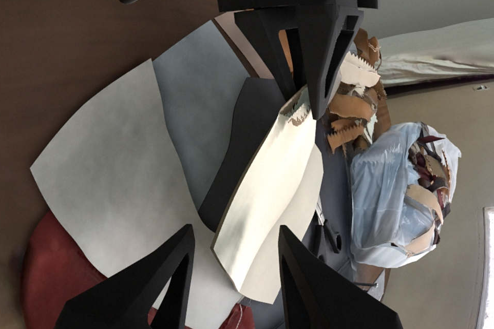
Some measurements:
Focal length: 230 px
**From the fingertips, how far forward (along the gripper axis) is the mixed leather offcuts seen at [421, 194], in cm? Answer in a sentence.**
The mixed leather offcuts seen at [421, 194] lies ahead of the gripper tips, along the gripper axis, by 13.1 cm.

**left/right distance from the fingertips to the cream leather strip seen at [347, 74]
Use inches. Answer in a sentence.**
The arm's lateral step to align the jaws with the cream leather strip seen at [347, 74] is 6.2 in to the right.

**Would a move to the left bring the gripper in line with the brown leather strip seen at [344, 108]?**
no

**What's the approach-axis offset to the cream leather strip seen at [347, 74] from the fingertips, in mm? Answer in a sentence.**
In the pointing direction, the distance still to close between the jaws and the cream leather strip seen at [347, 74] is 255 mm.

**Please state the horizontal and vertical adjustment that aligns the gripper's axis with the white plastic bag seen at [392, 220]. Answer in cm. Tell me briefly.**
Go 20.4 cm to the right and 11.0 cm down.

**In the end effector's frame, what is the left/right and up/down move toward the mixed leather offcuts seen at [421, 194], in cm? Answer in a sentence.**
It's 25.3 cm to the right and 7.8 cm down in the gripper's frame.

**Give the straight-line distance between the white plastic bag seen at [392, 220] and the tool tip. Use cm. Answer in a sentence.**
The straight-line distance between the gripper tips and the white plastic bag seen at [392, 220] is 26.0 cm.

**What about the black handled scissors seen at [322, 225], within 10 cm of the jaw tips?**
no

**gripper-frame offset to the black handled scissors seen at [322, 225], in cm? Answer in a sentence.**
Move 9.9 cm to the right, 10.9 cm down and 12.1 cm forward.

